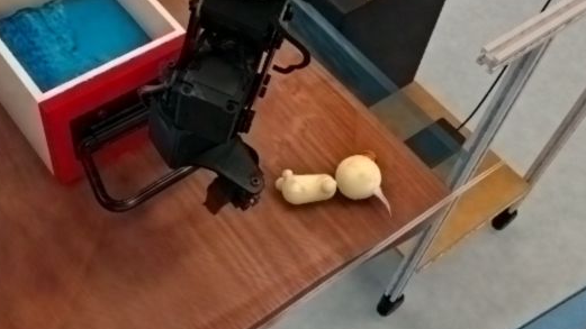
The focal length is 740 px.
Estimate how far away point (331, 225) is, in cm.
53.5
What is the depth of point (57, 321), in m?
0.475
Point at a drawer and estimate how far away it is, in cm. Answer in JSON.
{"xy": [61, 138], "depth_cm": 49.2}
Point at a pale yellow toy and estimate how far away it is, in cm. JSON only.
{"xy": [361, 177], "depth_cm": 52.9}
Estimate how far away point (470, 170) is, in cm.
90.0
